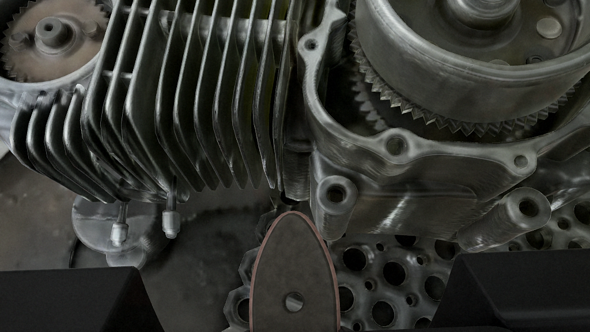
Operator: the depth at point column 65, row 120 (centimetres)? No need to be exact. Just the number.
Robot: 24
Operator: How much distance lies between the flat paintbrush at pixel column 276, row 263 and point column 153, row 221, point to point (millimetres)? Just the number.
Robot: 260
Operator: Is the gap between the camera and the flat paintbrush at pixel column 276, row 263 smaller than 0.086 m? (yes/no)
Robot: No
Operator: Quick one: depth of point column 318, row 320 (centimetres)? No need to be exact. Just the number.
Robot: 15
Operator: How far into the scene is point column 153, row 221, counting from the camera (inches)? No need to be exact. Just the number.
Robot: 15
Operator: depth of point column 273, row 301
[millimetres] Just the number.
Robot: 149
